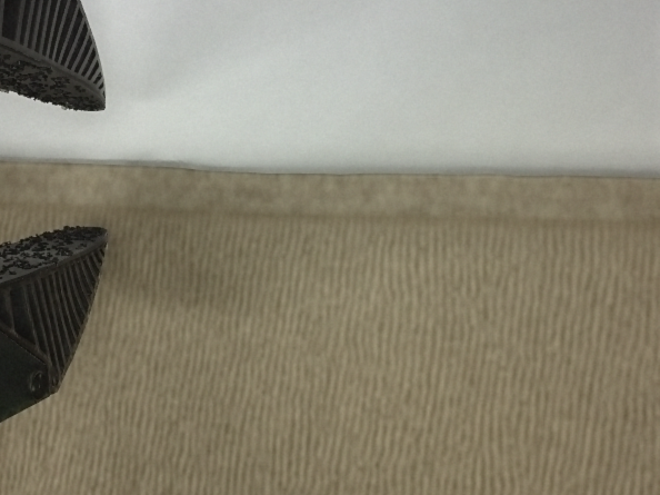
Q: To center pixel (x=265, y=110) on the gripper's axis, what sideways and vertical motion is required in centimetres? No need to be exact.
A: 4 cm to the right, 1 cm up
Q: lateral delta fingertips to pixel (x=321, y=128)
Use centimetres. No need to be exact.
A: 6 cm to the right
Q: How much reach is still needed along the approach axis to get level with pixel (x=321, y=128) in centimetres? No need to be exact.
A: 1 cm
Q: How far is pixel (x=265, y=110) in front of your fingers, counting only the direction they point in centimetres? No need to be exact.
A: 1 cm
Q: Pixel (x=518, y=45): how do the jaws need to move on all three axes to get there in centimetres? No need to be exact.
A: 11 cm to the right, 3 cm up, 1 cm forward
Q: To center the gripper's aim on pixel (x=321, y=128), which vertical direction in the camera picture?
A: up
